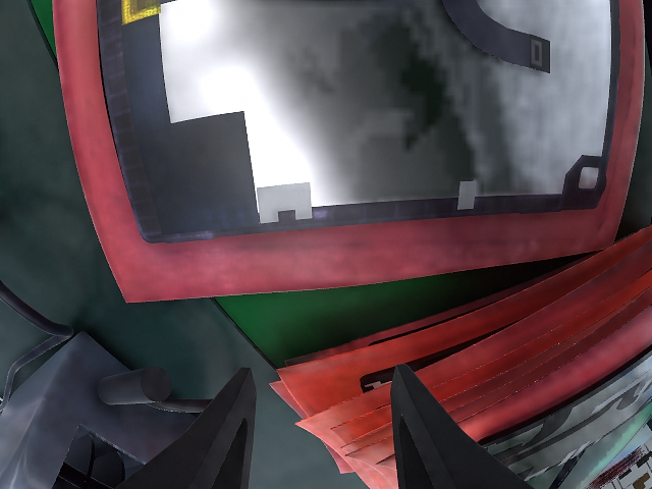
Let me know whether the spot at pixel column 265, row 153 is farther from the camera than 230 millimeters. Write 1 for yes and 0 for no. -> 0
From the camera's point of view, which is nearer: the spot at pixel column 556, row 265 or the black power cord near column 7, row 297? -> black power cord near column 7, row 297
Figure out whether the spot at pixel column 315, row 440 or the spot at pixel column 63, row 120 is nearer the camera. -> spot at pixel column 63, row 120
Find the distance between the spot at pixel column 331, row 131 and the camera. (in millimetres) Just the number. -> 112
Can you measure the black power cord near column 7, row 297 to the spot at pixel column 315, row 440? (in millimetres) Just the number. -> 233
